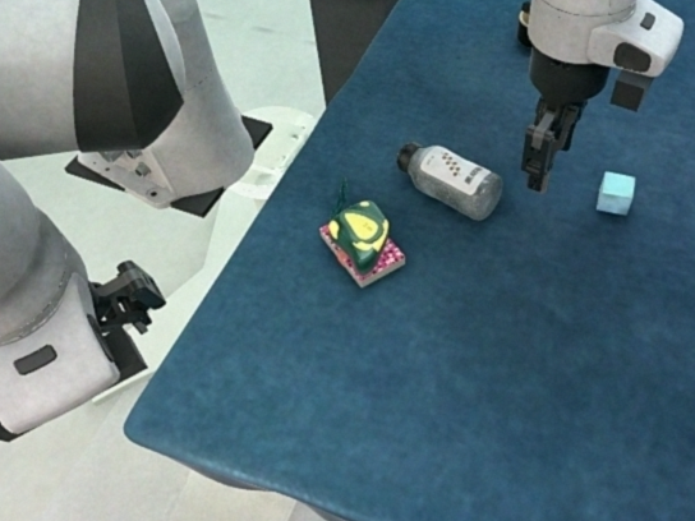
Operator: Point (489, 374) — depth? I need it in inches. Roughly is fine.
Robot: Around 26 in
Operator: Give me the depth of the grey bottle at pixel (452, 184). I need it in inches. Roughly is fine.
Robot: Around 30 in
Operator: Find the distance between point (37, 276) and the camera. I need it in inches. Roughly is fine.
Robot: Around 15 in
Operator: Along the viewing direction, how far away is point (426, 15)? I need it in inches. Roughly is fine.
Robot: Around 41 in
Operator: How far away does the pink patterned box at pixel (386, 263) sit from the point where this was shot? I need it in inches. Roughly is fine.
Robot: Around 29 in
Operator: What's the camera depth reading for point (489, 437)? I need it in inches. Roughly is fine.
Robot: Around 25 in
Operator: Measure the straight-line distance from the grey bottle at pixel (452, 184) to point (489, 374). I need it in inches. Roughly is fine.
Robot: Around 9 in
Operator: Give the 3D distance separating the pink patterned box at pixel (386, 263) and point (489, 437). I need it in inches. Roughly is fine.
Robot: Around 9 in
